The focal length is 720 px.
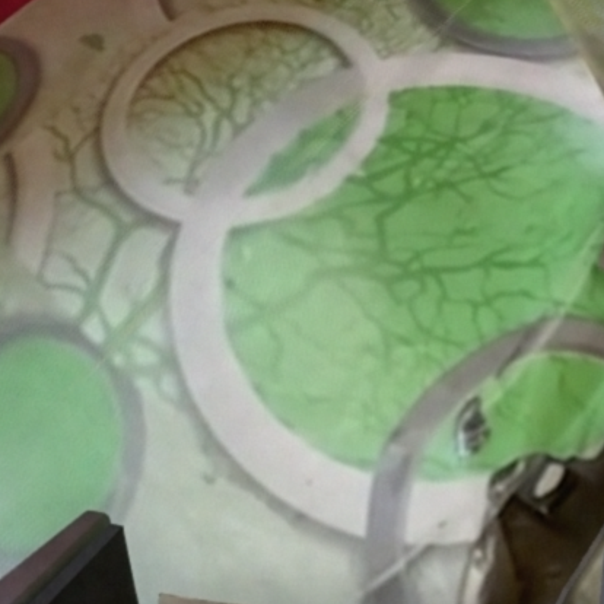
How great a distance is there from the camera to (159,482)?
15.9 cm

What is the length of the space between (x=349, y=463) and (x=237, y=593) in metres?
0.037

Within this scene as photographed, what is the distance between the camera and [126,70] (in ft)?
0.739

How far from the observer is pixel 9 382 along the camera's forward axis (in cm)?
17.8

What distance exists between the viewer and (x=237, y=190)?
0.633 ft

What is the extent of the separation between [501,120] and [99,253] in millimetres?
117

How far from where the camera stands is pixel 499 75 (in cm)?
19.6

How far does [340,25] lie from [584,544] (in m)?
0.169

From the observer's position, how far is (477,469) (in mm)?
146

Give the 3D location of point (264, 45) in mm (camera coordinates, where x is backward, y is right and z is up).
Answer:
(-219, -14, 81)

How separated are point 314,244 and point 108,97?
0.092m

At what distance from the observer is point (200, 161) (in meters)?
0.200

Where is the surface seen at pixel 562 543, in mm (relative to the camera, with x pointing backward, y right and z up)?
(-135, 50, -51)

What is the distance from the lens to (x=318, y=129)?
19.8 centimetres

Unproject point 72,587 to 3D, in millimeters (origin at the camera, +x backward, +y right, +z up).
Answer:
(-81, -29, -35)

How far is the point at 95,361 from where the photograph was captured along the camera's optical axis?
17.6 cm

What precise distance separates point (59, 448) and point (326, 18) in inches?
6.05
